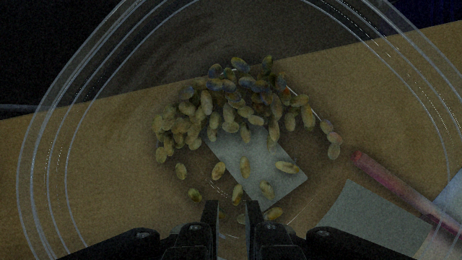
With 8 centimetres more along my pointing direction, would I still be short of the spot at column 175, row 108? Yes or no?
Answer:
No
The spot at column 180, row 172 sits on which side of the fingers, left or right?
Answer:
Left
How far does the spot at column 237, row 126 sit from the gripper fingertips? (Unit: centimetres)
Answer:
7.5 centimetres
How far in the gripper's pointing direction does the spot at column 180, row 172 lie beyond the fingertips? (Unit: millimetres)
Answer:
66 millimetres
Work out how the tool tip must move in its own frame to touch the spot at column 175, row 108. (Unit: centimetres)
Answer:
Left: 4.2 centimetres, then up: 6.3 centimetres, then forward: 5.1 centimetres
